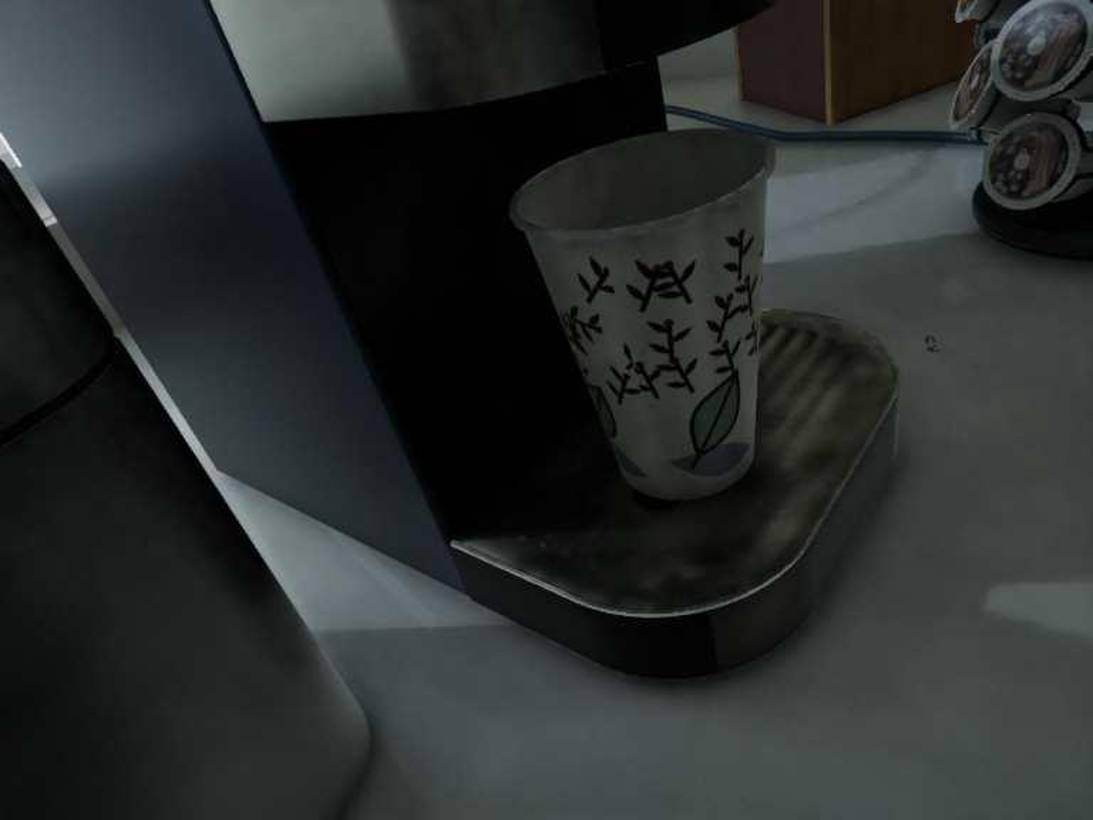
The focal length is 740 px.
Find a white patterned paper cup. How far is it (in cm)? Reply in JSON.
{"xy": [661, 332], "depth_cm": 22.9}
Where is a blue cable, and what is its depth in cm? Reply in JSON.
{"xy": [918, 137], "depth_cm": 60.6}
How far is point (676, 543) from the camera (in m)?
0.267
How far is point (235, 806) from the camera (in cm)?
22.1
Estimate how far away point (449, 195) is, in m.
0.260
